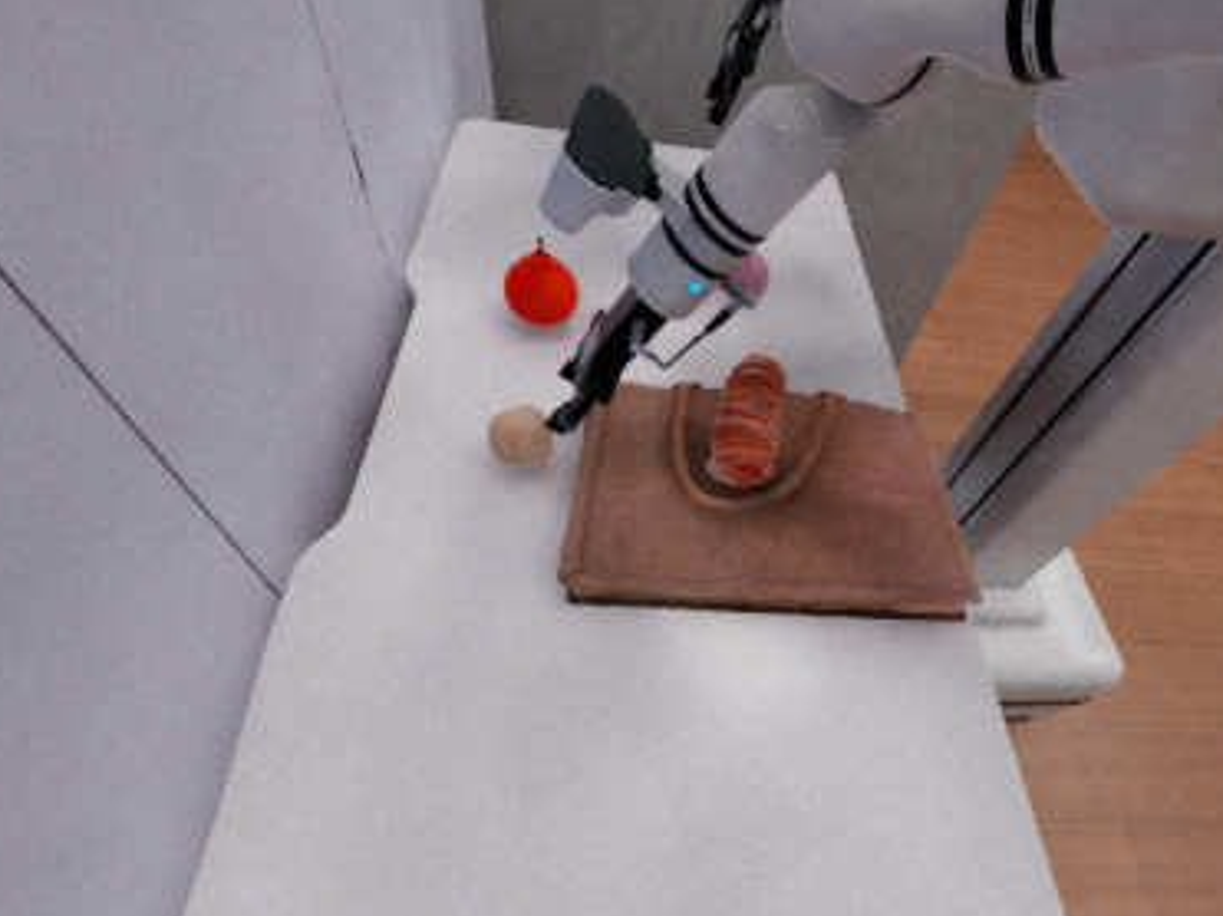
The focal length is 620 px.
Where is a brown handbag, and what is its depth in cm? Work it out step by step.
Pixel: (858, 528)
Endpoints: (574, 491), (951, 509)
Apparent size = sqrt((951 - 574)^2 + (509 - 491)^2) = 377 px
Actual size: about 36.2 cm
Distance = focal length * actual size / apparent size = 620 * 36.2 / 377 = 59.5 cm
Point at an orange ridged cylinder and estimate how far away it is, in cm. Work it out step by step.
Pixel: (753, 397)
Endpoints: (739, 484), (755, 353)
Apparent size = sqrt((755 - 739)^2 + (484 - 353)^2) = 132 px
Actual size: about 13.5 cm
Distance = focal length * actual size / apparent size = 620 * 13.5 / 132 = 63.4 cm
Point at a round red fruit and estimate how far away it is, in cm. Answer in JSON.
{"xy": [555, 288], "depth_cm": 67.0}
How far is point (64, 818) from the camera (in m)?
0.291
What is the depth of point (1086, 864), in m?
1.193
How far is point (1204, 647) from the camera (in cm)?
151.7
